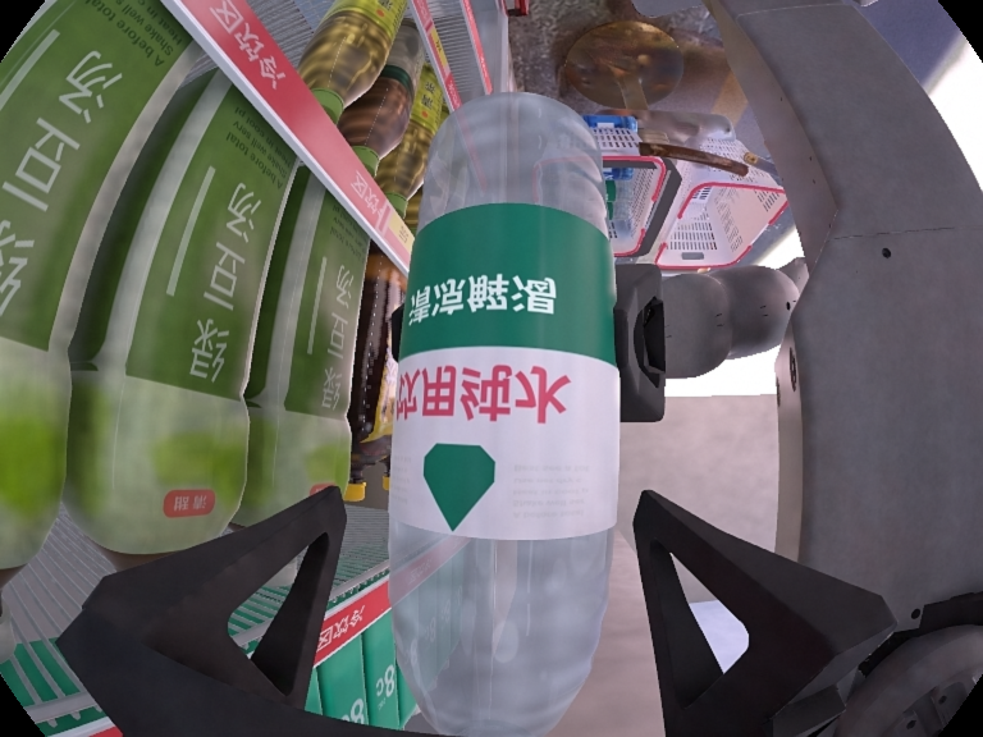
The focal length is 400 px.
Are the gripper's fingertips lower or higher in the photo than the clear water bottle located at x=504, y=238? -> The gripper's fingertips are lower in the photo.
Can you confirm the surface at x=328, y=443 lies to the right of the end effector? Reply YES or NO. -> NO
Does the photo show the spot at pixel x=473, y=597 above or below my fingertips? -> In the photo, the spot at pixel x=473, y=597 is below the fingertips.
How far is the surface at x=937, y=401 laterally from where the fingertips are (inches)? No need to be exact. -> Maybe 11 inches right.
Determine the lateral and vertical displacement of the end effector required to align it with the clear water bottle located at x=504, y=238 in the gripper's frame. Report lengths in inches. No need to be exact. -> You'd go 0 inches right and 3 inches up.
